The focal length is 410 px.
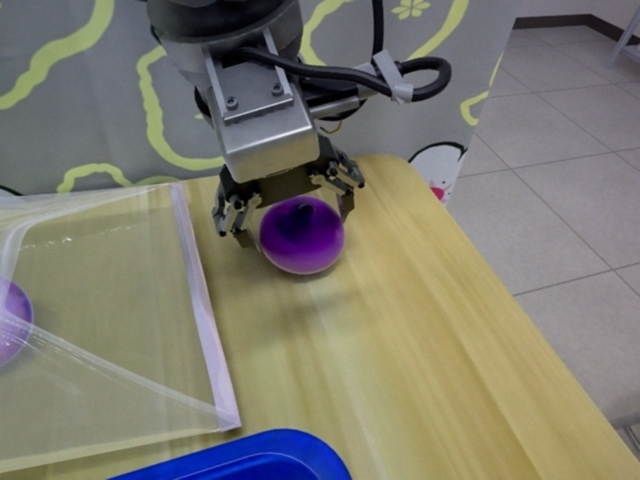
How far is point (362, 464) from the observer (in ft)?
0.973

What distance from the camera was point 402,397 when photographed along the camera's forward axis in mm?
332

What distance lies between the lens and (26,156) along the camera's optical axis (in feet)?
1.398

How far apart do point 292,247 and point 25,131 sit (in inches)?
11.52

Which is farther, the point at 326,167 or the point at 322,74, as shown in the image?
the point at 326,167

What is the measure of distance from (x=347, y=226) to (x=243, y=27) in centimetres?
29.6

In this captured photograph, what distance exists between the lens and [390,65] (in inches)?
6.55

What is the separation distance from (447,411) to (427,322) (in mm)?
82

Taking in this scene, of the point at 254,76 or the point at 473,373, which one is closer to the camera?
the point at 254,76

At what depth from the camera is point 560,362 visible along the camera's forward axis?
1.194ft

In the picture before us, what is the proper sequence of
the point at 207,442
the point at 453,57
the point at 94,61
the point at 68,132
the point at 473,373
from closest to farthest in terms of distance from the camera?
the point at 207,442 → the point at 473,373 → the point at 94,61 → the point at 68,132 → the point at 453,57

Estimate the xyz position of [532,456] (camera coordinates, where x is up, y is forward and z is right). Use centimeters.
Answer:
(-16.1, 30.8, 15.9)

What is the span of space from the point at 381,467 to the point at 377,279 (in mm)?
171

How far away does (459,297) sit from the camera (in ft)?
1.328

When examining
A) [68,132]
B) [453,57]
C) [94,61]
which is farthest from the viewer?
[453,57]

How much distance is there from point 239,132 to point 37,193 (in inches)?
15.82

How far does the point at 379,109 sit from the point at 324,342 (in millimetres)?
315

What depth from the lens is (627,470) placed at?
1.003 feet

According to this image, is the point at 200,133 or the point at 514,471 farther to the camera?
the point at 200,133

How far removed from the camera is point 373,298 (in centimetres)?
39.7

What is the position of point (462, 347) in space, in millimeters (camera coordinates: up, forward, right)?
(-95, 368, 127)

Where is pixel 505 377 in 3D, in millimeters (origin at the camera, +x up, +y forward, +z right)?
(-116, 351, 157)

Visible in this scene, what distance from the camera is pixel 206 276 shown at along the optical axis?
1.320ft
